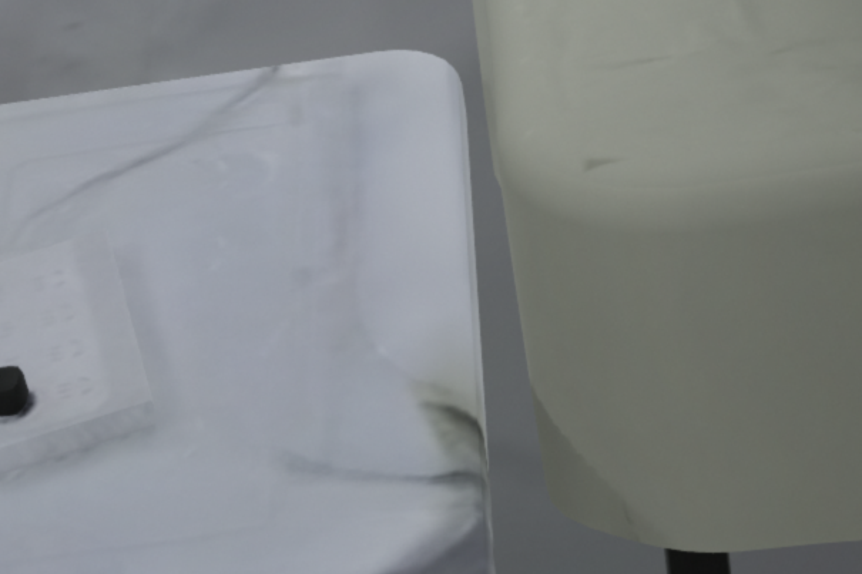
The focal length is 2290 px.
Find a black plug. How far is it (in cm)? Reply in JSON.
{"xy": [12, 392], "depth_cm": 133.5}
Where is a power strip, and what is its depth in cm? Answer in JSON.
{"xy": [71, 294], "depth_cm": 144.8}
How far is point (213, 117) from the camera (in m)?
1.65
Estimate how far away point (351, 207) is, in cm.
151.9
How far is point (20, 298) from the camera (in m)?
1.45
